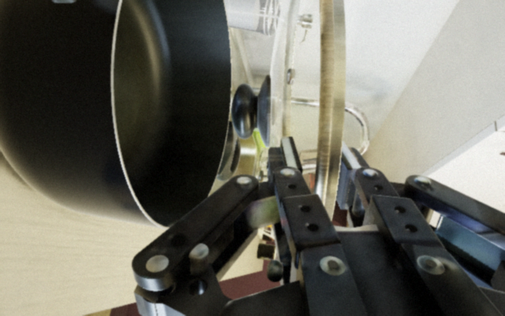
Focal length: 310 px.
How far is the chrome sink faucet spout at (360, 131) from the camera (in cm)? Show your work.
Real span ≈ 13.8 cm
Opposite edges: (353, 104), (366, 150)
Apparent span = √((366 - 353)² + (150 - 104)²) = 48 px
Depth = focal length × real span / apparent span = 310 × 13.8 / 48 = 89.1 cm
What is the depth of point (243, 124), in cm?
23.7
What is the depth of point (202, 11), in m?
0.34
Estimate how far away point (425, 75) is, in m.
0.83
